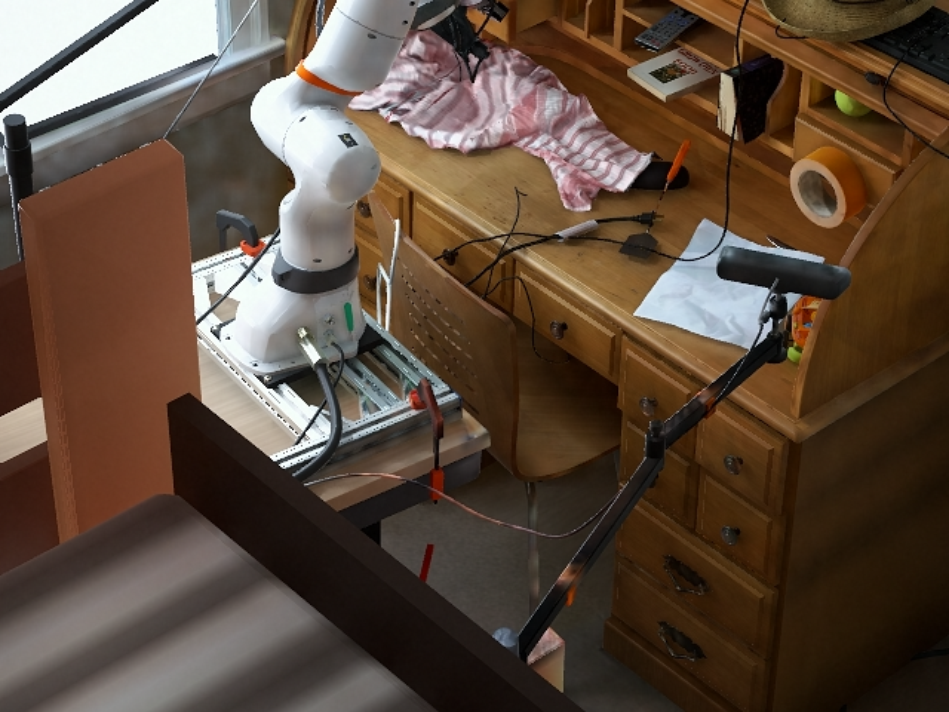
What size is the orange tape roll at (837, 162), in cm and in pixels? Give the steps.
True size ~ 11.7 cm
Opposite edges: (808, 154), (847, 219)
Size in the image = sqrt((847 - 808)**2 + (219 - 154)**2) = 76 px
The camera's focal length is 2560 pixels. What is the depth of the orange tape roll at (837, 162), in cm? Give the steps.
Distance = focal length * true size / size in the image = 2560 * 11.7 / 76 = 394.1 cm
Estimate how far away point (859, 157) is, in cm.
395.1
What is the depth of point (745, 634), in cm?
409.9
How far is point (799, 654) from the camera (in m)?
4.141
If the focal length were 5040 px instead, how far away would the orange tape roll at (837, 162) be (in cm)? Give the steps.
Distance = focal length * true size / size in the image = 5040 * 11.7 / 76 = 775.9 cm
